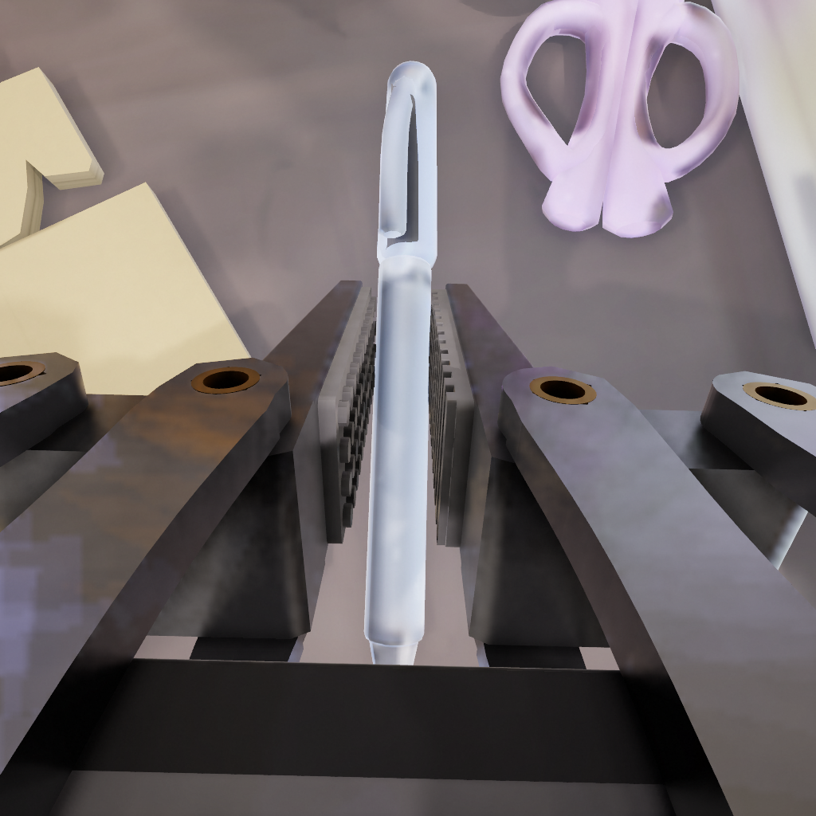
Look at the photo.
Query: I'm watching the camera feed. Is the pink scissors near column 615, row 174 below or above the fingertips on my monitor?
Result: above
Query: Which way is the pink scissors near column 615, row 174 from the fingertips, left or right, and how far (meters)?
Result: right by 0.063 meters
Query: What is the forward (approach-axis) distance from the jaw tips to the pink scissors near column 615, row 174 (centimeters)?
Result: 6.3 centimeters
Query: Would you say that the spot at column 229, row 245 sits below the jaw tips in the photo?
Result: no
